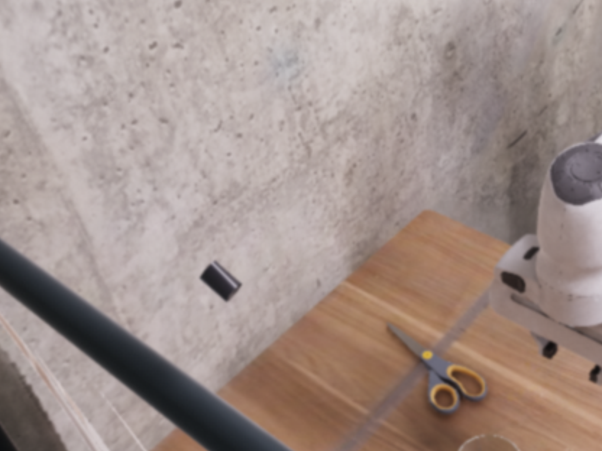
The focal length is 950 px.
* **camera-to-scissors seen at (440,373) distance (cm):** 135
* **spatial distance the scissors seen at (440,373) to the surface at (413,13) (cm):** 53
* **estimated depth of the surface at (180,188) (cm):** 121
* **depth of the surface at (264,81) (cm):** 124
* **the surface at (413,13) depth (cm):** 141
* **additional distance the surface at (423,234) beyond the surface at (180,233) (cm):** 35
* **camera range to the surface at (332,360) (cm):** 142
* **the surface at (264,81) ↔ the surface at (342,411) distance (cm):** 48
